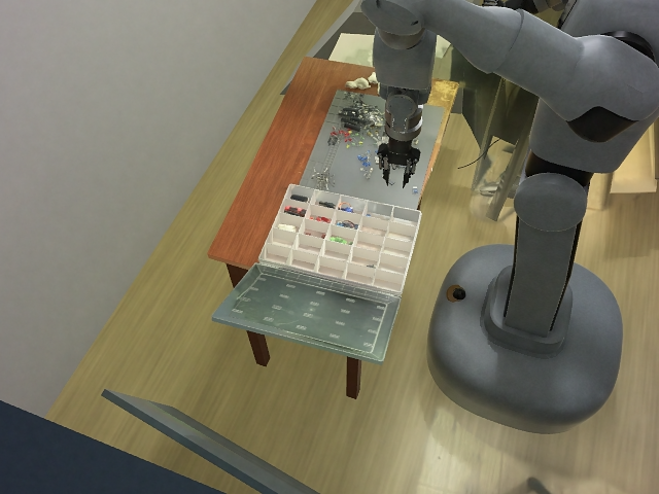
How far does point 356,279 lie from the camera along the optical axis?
132.2 cm

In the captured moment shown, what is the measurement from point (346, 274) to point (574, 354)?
0.810 meters

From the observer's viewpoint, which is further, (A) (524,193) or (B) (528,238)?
(B) (528,238)

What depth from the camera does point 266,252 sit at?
1.351 m

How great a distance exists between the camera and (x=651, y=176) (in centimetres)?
209.2

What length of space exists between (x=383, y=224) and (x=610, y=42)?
670mm

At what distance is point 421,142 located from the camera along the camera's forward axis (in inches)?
61.15

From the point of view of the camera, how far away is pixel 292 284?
1259mm

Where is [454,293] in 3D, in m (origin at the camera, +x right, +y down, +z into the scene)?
(0.386, 0.144, 1.820)

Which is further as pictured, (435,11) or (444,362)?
(444,362)

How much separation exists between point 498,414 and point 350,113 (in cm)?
96.7

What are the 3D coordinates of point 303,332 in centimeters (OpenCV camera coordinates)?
(-4.9, 16.1, 110.7)

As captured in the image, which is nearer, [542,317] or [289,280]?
[289,280]

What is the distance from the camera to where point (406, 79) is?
1002 millimetres

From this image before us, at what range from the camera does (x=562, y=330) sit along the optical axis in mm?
1666

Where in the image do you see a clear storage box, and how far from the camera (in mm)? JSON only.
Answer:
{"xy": [273, 303], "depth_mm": 1186}

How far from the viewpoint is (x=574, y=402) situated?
5.391 feet

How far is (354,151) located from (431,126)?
22.8 centimetres
